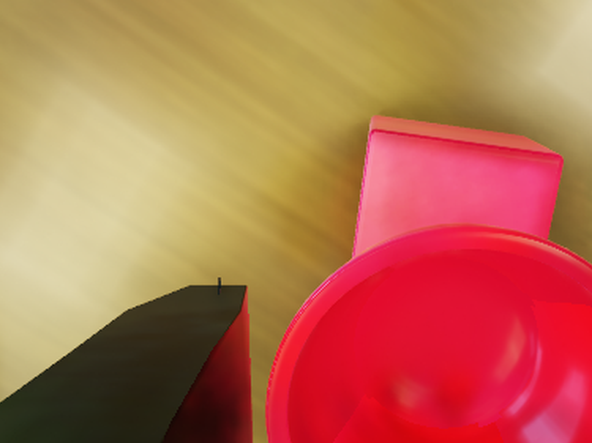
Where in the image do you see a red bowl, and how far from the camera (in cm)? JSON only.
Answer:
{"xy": [524, 355], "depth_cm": 9.5}

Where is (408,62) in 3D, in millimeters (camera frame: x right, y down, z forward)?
(21, -30, 118)

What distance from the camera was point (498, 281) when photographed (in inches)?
3.65

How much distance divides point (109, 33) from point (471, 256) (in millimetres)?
78

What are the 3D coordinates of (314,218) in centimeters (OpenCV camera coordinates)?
(0.4, -0.1, 12.7)

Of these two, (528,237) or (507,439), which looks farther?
(507,439)

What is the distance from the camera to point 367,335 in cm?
9.7

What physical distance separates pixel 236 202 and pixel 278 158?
0.012m

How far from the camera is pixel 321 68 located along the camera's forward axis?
0.394 feet

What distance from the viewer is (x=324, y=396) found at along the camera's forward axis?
91 mm

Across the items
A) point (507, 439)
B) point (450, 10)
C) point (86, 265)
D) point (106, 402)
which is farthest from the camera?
point (86, 265)

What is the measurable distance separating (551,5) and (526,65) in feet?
0.037

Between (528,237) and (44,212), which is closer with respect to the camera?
(528,237)

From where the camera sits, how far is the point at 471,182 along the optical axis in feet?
0.310

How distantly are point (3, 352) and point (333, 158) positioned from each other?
3.14 inches

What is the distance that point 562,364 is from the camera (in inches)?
3.49

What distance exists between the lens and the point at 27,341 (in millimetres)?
141

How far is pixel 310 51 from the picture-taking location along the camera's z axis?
119 mm
